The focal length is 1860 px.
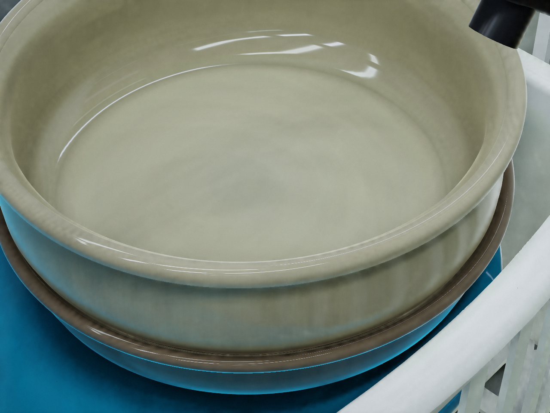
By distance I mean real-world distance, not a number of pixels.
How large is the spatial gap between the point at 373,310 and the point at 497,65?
8.0 cm

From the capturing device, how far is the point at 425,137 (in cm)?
53.3

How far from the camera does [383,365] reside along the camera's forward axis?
1.672ft

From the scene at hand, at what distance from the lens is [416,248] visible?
18.12 inches

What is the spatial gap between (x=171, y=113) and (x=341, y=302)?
0.109 metres

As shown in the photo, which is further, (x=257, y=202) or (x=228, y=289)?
(x=257, y=202)

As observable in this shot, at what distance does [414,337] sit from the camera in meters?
0.488

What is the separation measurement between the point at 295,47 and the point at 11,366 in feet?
0.426

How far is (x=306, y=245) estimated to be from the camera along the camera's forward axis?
19.72 inches

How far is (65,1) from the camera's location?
526mm

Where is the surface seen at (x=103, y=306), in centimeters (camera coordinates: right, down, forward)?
(-4.3, 2.5, 46.7)

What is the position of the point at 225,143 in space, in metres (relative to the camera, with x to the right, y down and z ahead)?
(-0.014, -0.018, 0.532)

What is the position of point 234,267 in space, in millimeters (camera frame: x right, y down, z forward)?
(-9, 14, 441)

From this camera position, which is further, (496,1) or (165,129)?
(165,129)

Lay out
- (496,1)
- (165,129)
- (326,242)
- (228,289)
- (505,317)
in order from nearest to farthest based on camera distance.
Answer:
(496,1)
(505,317)
(228,289)
(326,242)
(165,129)

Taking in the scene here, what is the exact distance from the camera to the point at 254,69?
557mm

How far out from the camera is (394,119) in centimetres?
53.8

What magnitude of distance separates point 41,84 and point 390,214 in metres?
0.106

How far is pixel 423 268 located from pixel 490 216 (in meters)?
0.033

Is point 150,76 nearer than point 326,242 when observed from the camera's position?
No

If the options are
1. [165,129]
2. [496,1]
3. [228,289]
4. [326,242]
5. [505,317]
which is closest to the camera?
[496,1]

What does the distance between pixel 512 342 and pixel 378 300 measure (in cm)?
3.5

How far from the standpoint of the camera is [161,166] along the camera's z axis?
20.67 inches
